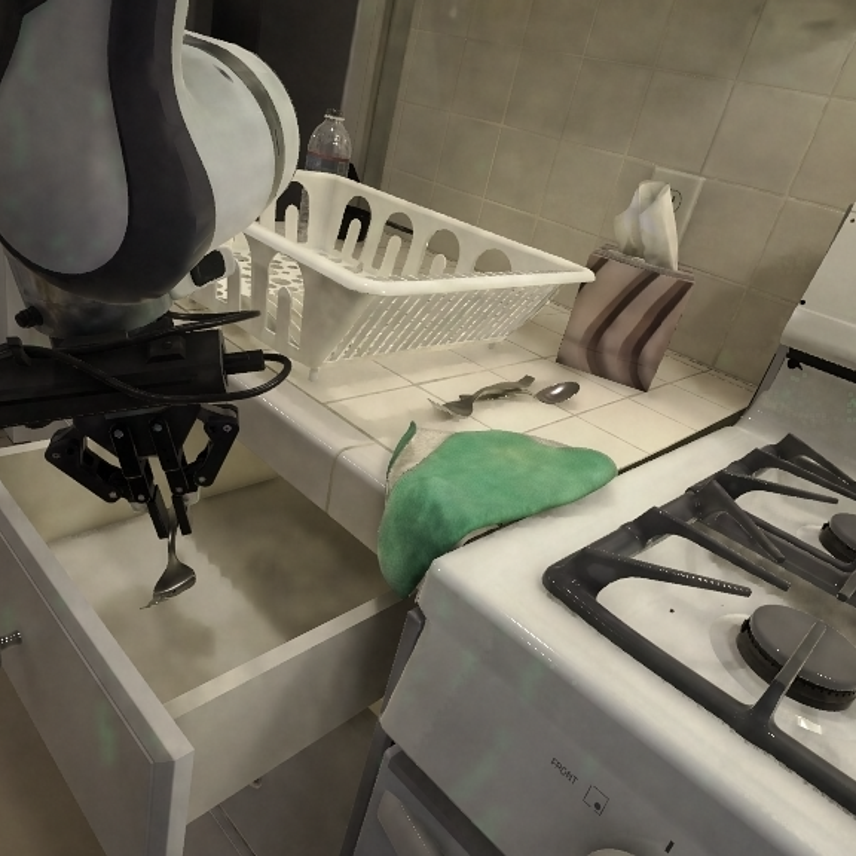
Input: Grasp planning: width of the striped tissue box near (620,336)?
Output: 4.4 inches
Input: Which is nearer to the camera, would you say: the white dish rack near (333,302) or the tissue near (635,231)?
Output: the white dish rack
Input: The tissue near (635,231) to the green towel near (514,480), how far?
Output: 16.3 inches
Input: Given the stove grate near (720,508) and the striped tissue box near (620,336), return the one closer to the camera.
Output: the stove grate
